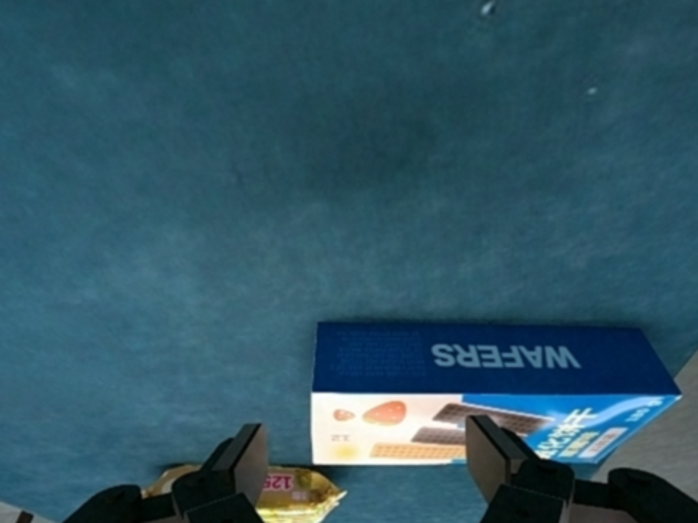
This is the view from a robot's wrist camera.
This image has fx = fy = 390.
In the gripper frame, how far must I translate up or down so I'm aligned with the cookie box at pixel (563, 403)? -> Go 1.1 centimetres down.
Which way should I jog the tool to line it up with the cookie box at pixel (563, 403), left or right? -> Right.
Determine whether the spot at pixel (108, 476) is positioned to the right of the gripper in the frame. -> No
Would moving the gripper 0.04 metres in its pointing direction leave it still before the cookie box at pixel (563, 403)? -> Yes
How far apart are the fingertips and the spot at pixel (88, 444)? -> Close to 34.2 centimetres.
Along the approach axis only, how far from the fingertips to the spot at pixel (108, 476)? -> Estimated 25.8 centimetres.
